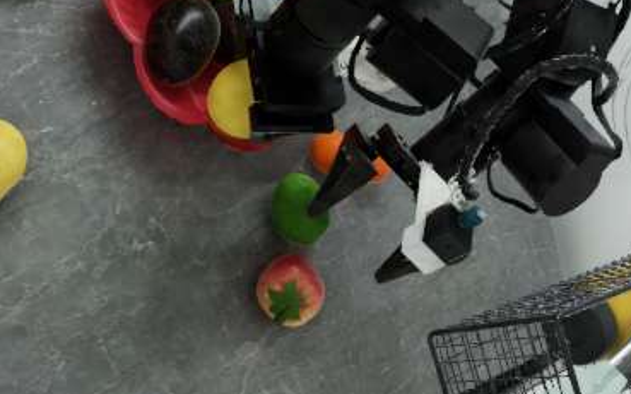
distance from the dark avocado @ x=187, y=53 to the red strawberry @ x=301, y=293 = 23 cm
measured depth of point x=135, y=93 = 80 cm
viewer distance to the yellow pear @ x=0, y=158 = 65 cm
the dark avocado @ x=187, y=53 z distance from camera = 76 cm
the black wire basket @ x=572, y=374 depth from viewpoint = 49 cm
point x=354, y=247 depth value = 95 cm
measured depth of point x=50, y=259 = 72 cm
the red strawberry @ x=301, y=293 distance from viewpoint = 83 cm
